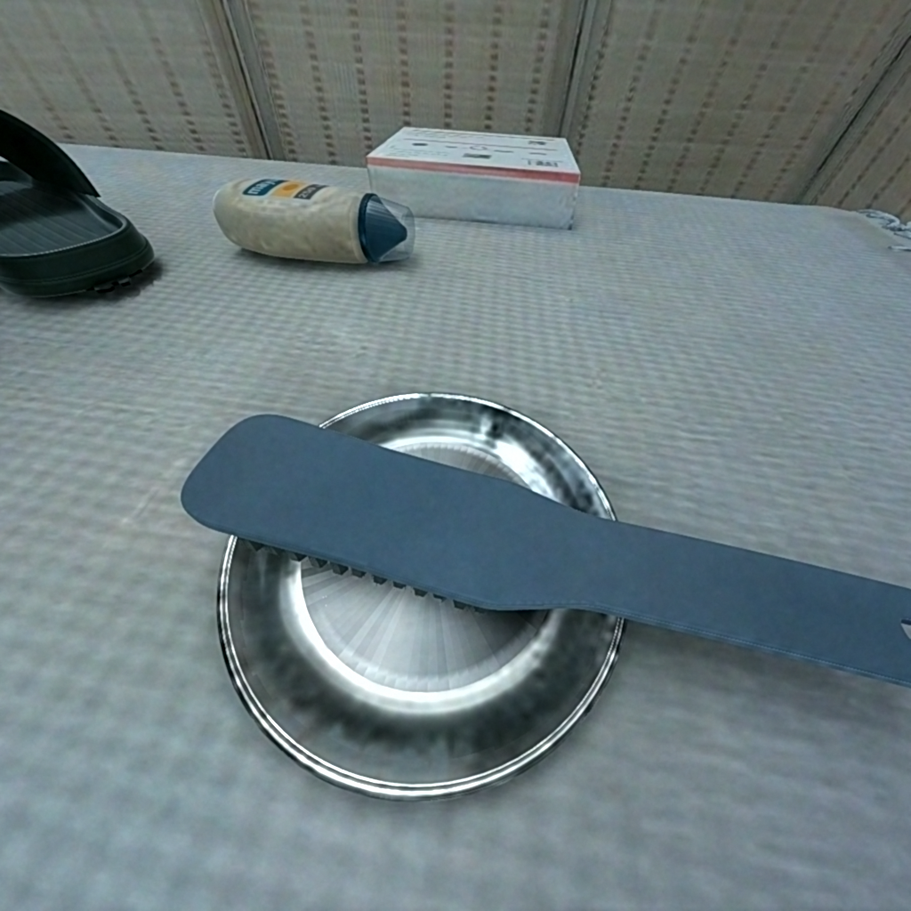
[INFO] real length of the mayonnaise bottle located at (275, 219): 112 mm
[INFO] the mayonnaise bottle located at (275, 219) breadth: 58 mm
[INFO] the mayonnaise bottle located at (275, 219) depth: 233 mm
